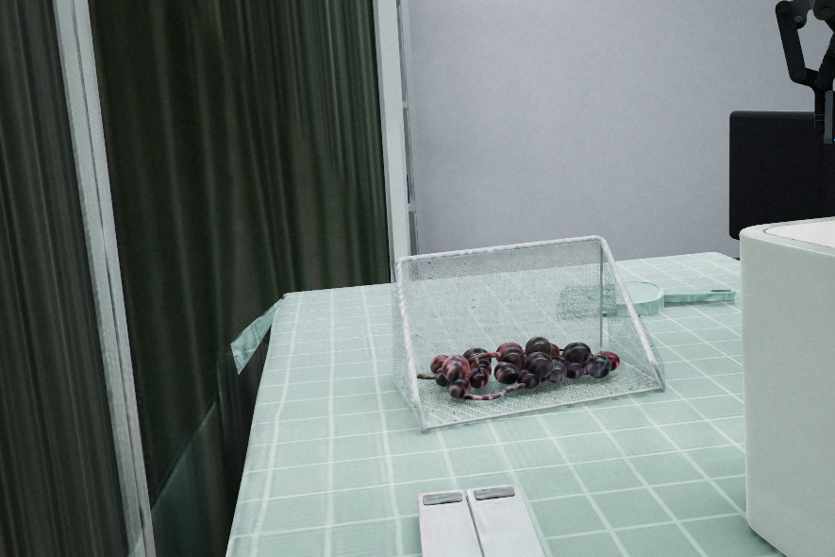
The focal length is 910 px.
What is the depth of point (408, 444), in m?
0.647
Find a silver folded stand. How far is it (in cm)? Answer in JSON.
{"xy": [492, 553], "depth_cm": 45.4}
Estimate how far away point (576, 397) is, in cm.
72.3
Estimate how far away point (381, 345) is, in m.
0.914
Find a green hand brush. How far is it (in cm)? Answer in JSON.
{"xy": [651, 295], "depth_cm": 99.8}
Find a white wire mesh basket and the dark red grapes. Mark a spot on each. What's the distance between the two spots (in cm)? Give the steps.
White wire mesh basket: at (399, 262), depth: about 75.3 cm
Dark red grapes: at (457, 379), depth: about 71.2 cm
Gap across the image: about 10.4 cm
Depth gap = 75.3 - 71.2 = 4.1 cm
Total distance = sqrt(gap across the image^2 + depth gap^2) = sqrt(10.4^2 + 4.1^2) = 11.2 cm
